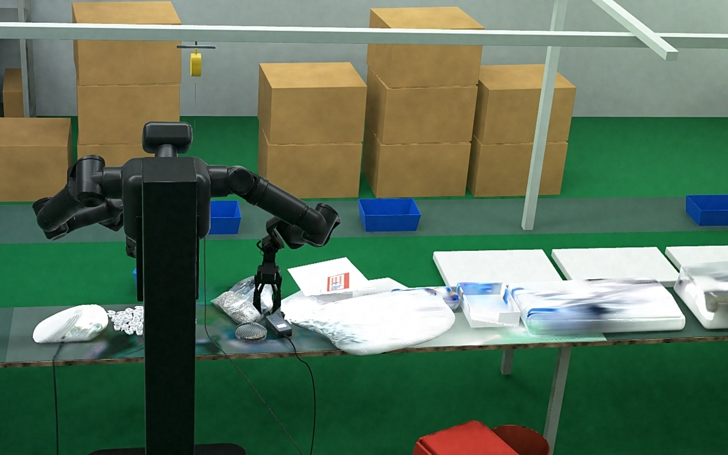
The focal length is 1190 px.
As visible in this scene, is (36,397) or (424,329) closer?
(424,329)

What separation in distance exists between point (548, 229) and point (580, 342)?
0.907m

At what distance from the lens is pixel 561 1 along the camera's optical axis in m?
4.628

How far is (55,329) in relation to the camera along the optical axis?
4.002 metres

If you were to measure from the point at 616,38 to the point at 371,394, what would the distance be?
2.018 m

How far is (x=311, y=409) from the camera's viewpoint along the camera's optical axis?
505.4 cm

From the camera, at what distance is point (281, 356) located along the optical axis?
4.079 meters

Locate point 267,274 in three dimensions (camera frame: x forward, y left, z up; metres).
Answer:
(3.942, 0.320, -0.156)

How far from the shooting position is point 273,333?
4170 millimetres

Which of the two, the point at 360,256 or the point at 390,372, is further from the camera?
the point at 390,372

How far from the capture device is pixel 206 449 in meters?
4.250

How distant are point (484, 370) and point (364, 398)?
0.617 meters

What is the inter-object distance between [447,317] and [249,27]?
4.196ft

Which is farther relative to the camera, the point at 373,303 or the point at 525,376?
the point at 525,376

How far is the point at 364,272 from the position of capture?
462.7 centimetres

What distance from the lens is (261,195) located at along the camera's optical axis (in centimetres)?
365.7

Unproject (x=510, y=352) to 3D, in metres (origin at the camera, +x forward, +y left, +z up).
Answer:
(5.349, -0.661, -0.563)
